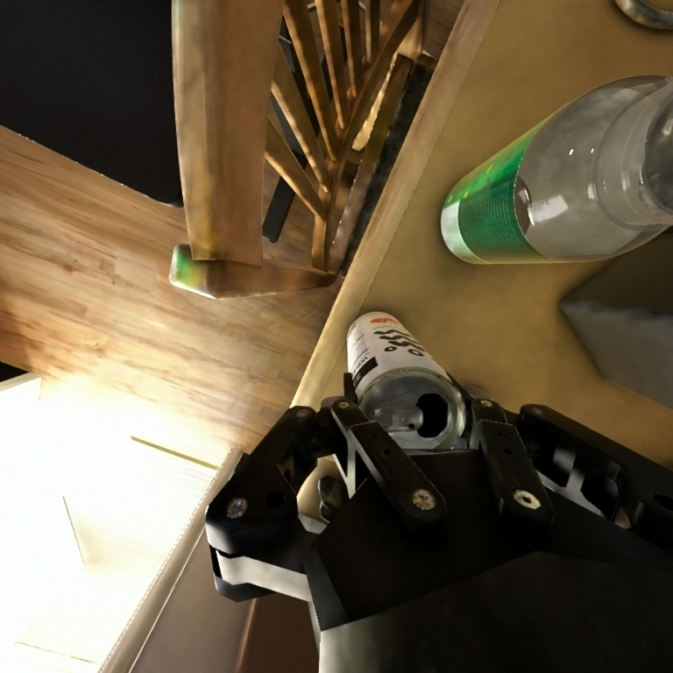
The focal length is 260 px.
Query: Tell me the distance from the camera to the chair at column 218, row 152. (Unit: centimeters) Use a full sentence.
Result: The distance from the camera to the chair at column 218, row 152 comes out to 14.3 cm.
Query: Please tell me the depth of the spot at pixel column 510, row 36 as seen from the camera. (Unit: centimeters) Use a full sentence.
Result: The distance from the camera to the spot at pixel column 510, row 36 is 20.3 cm.
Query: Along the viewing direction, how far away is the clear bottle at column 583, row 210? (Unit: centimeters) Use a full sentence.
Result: Seen from the camera, the clear bottle at column 583, row 210 lies at a depth of 11.5 cm.
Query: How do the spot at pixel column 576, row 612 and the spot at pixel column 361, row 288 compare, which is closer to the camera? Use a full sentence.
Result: Of the spot at pixel column 576, row 612 and the spot at pixel column 361, row 288, the camera is closer to the spot at pixel column 576, row 612.
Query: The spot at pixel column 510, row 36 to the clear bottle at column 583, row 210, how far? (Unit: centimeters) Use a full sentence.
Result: Taking depth into account, the spot at pixel column 510, row 36 and the clear bottle at column 583, row 210 are 20.3 cm apart.
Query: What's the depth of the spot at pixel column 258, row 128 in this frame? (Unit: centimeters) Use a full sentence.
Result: The distance from the camera to the spot at pixel column 258, row 128 comes out to 17.4 cm.
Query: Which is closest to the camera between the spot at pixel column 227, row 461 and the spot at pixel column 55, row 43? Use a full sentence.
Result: Looking at the spot at pixel column 227, row 461 and the spot at pixel column 55, row 43, the camera sits closer to the spot at pixel column 55, row 43.
